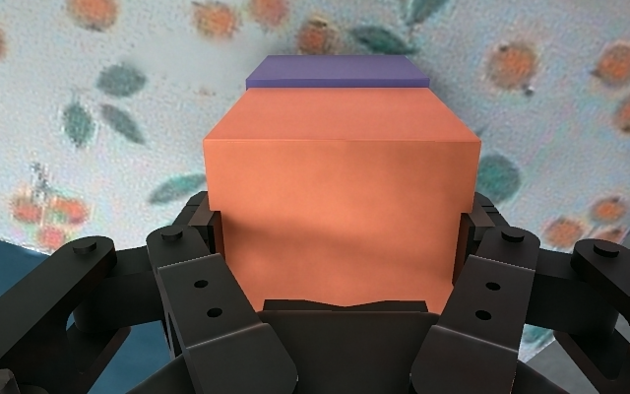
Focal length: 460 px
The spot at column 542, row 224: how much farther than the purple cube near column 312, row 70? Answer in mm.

81 millimetres

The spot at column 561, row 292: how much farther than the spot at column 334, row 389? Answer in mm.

34 millimetres

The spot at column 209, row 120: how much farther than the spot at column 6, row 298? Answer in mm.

168 millimetres

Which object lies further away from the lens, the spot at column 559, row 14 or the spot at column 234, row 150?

the spot at column 559, row 14

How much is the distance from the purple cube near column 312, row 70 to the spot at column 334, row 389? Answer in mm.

151 millimetres

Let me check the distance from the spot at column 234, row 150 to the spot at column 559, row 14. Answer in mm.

196 millimetres

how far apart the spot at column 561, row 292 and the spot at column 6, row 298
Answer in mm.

114 millimetres

